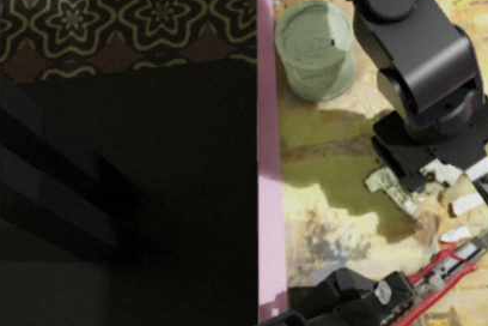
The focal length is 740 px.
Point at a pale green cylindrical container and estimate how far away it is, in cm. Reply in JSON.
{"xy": [330, 70], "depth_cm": 75.9}
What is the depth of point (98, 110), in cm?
142.4
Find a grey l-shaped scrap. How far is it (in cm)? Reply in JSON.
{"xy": [388, 180], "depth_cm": 79.4}
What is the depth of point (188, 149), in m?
1.380
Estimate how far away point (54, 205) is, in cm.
104.5
